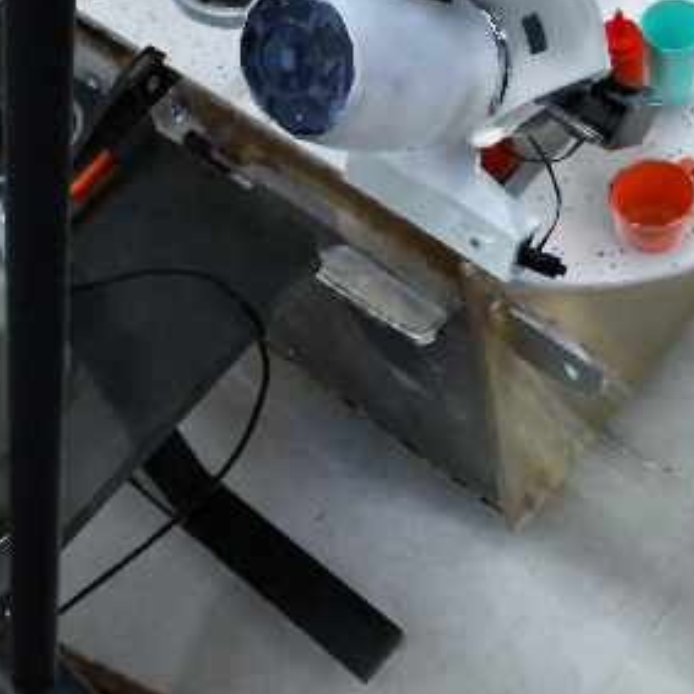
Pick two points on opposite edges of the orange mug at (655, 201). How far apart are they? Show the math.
Physical size ≈ 6.5 cm
Opposite edges: (655, 159), (655, 255)
Size in the image = 255 − 159 = 96 px
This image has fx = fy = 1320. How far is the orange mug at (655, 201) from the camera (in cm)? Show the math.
Depth = focal length × physical size ÷ size in the image = 1320 × 6.5 ÷ 96 = 89.4 cm
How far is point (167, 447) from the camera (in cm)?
129.4
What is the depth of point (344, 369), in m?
1.404
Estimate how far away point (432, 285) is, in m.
1.025
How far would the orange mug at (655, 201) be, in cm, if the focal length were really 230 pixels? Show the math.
Depth = focal length × physical size ÷ size in the image = 230 × 6.5 ÷ 96 = 15.6 cm
